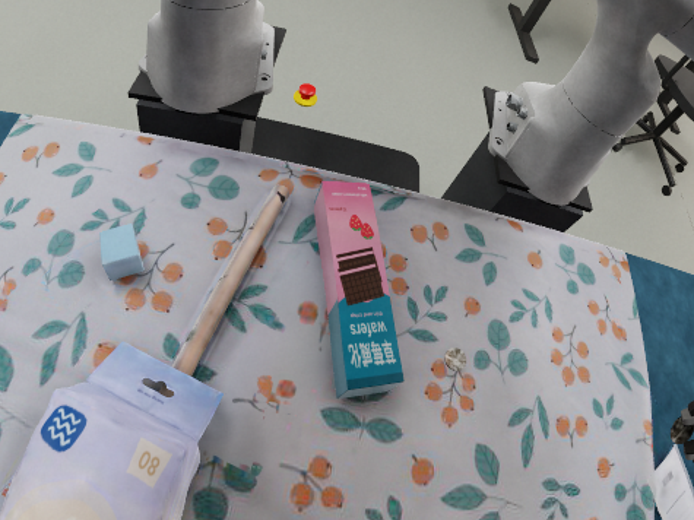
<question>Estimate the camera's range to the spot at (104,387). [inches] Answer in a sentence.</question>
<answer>The camera is separated from the spot at (104,387) by 12.5in.</answer>
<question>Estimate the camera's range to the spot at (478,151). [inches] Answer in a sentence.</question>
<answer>The camera is separated from the spot at (478,151) by 27.9in.</answer>
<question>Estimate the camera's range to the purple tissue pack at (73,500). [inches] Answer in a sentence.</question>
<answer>The camera is separated from the purple tissue pack at (73,500) by 9.0in.</answer>
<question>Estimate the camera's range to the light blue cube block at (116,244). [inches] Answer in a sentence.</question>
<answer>The camera is separated from the light blue cube block at (116,244) by 14.9in.</answer>
